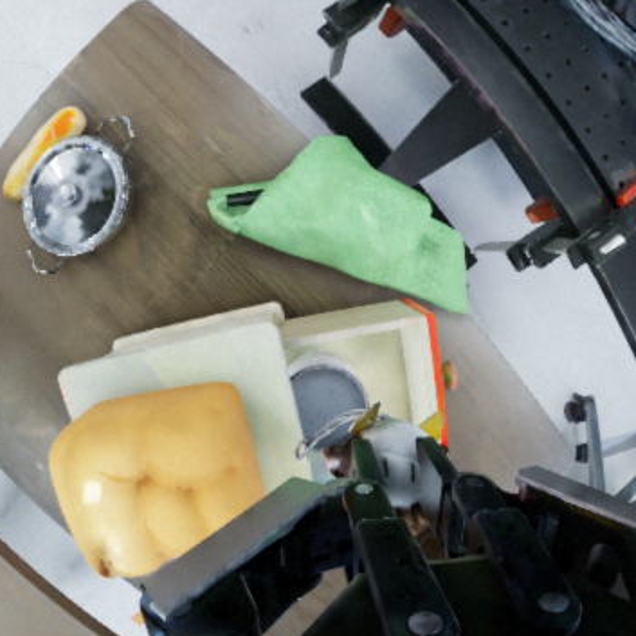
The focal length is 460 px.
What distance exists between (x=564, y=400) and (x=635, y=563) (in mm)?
1244

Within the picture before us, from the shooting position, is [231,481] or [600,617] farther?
[231,481]

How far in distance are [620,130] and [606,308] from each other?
3.318ft

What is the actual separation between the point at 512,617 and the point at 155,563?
222 mm

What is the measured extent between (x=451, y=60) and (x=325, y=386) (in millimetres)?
262

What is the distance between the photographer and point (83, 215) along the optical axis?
329 mm

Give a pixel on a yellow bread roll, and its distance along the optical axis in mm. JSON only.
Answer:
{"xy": [42, 139], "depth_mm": 325}

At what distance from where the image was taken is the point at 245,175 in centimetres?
36.0

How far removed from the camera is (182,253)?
1.205 feet

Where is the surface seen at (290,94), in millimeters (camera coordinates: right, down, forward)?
(-68, -545, 1022)

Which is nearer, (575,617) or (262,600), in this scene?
(575,617)

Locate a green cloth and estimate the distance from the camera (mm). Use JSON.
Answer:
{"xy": [316, 224], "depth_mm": 336}

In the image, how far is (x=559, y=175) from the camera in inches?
11.91

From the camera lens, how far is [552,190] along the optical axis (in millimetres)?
306

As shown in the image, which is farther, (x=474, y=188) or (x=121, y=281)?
(x=474, y=188)

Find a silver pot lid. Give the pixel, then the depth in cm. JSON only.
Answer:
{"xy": [62, 197], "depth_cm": 31.6}

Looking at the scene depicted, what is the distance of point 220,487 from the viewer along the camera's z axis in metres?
0.219

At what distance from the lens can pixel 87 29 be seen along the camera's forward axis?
972 mm

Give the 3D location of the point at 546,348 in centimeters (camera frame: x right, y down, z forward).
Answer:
(61.5, 7.1, 111.9)

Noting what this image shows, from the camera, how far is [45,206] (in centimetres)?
32.6
